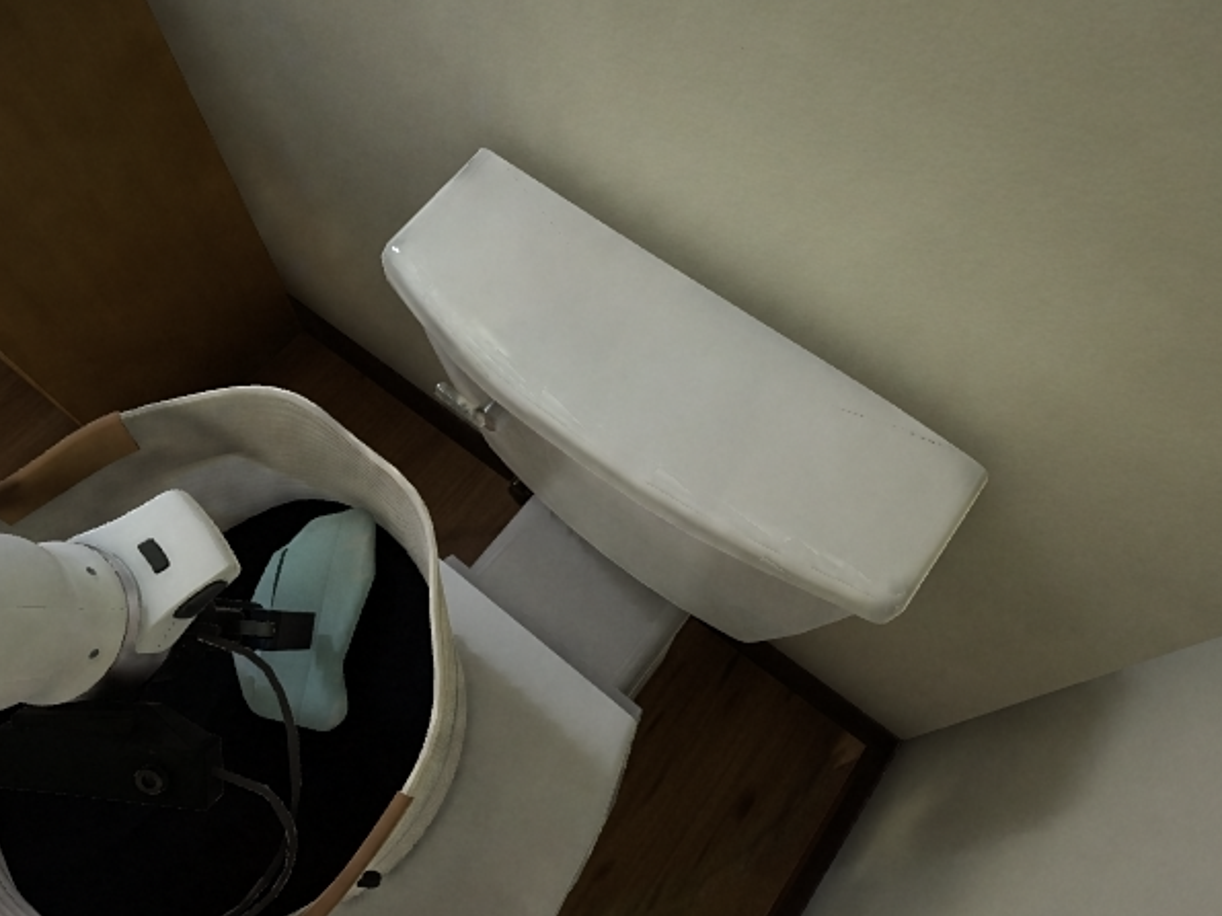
How long is the white toilet tank at pixel 619,395 please? Measure in cm. Answer in a sentence. Answer: In real life, the white toilet tank at pixel 619,395 is about 47.7 centimetres long.
In this image, is the white toilet tank at pixel 619,395 narrower than 30 centimetres? Yes or no? Answer: Yes
How far off is the white toilet tank at pixel 619,395 from whoever took this picture? Measure in cm. Answer in a sentence. Answer: From where the picture was taken, the white toilet tank at pixel 619,395 is about 64.0 centimetres away.
